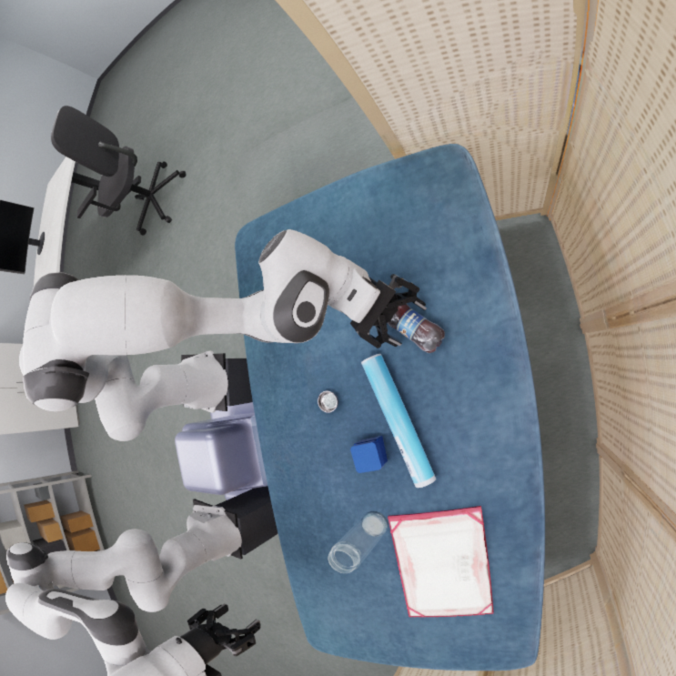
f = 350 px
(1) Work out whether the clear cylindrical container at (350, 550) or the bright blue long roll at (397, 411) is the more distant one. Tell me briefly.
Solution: The more distant is the bright blue long roll.
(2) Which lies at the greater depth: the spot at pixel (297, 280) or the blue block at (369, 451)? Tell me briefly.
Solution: The blue block at (369, 451) is further.
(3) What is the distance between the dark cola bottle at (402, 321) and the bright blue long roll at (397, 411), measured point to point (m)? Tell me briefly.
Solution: Roughly 0.186 m.
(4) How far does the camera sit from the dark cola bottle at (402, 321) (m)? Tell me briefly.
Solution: About 0.693 m from the camera.
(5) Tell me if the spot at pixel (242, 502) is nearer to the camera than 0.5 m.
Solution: Nope.
